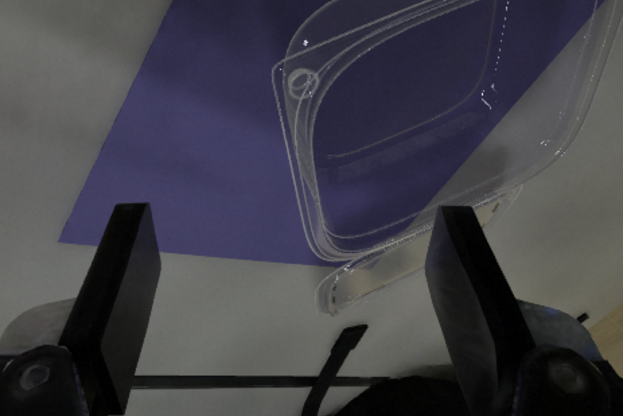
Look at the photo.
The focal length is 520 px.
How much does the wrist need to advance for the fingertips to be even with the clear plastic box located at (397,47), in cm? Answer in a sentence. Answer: The forward distance from the fingertips along the approach axis to the clear plastic box located at (397,47) is 18.2 centimetres.
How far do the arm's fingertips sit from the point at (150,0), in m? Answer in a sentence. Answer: The gap between the jaw tips and the point at (150,0) is about 0.144 metres.
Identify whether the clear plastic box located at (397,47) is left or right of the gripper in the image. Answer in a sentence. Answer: To grasp the clear plastic box located at (397,47), the jaws have to slide right.
